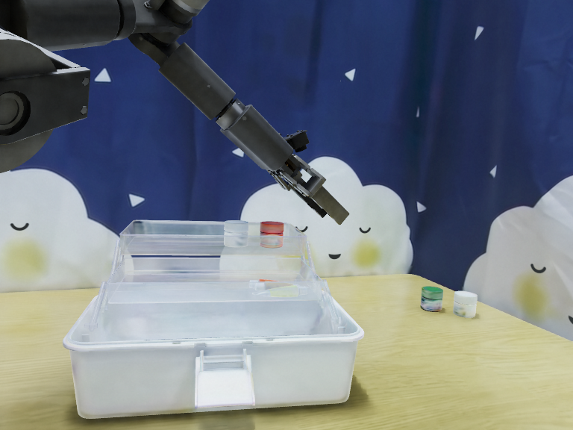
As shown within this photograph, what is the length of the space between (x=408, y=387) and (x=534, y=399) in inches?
4.91

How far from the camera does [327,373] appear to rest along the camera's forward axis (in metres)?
0.420

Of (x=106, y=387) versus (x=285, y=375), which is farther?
(x=285, y=375)

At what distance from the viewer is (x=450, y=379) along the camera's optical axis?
0.488 metres

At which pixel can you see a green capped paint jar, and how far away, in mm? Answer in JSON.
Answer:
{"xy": [430, 307], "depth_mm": 709}

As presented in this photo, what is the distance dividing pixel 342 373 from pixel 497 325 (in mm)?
351

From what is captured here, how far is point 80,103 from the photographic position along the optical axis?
0.898ft

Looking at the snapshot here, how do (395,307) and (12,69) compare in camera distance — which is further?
(395,307)

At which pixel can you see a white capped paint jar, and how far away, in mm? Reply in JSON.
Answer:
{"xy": [469, 309], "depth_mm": 687}

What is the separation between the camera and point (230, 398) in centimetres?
35.8

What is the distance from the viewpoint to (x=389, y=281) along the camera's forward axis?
886 mm

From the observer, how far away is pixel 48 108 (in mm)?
253

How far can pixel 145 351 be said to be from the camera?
1.264ft

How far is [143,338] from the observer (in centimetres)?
52.7

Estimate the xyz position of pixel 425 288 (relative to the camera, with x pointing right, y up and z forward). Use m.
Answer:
(0.223, -0.118, 0.722)

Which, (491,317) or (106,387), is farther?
(491,317)

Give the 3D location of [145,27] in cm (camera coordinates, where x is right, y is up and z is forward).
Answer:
(-14.7, 19.6, 47.0)

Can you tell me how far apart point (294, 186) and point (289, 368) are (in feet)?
0.850

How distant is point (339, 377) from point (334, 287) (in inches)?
16.00
